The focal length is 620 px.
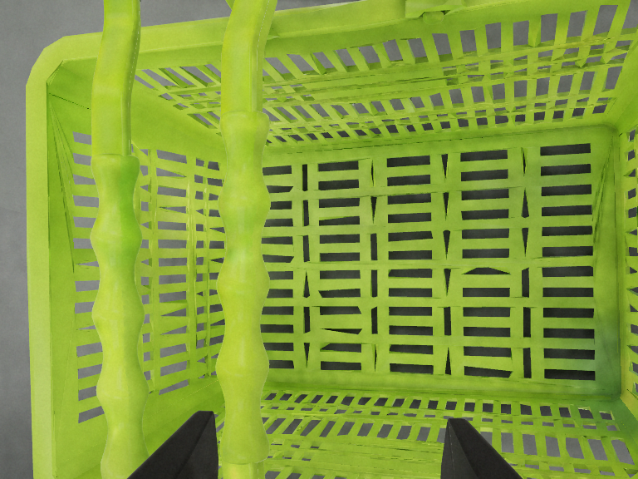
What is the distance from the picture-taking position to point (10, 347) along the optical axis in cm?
55.7

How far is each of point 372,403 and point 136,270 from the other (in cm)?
18.1

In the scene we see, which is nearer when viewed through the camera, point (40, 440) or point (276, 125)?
point (40, 440)

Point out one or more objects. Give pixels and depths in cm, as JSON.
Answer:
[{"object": "green basket", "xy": [97, 75], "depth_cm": 15.3}]

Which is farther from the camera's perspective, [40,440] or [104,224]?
[40,440]

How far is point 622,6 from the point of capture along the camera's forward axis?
0.269 m

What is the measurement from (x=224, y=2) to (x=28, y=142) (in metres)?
0.234

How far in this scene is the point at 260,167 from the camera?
14.4cm

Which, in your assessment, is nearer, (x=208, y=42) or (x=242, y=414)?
(x=242, y=414)

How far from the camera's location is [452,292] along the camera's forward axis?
0.442 metres

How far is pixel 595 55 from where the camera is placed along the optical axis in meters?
0.315

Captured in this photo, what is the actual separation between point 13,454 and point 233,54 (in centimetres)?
53.5

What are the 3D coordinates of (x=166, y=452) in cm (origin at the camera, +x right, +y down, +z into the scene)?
(-2.2, 3.1, 9.0)

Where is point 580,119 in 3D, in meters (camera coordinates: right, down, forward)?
(0.171, -0.079, 0.407)

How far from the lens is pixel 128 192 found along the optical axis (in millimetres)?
152

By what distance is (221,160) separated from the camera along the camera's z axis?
47.7cm

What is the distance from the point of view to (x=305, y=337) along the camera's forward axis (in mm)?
472

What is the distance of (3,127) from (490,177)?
0.429 m
